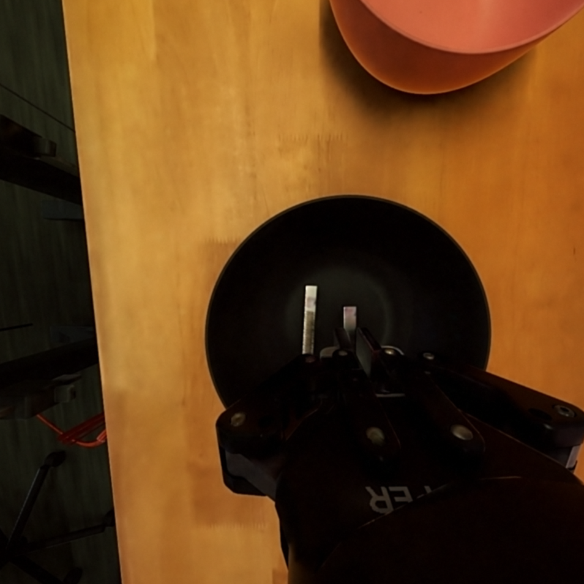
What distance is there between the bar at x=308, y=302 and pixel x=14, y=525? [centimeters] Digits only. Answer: 186.3
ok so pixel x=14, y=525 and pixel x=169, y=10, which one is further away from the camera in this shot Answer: pixel x=14, y=525
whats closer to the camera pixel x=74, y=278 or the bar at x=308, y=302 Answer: bar at x=308, y=302
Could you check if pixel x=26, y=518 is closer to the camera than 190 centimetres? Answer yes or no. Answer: yes
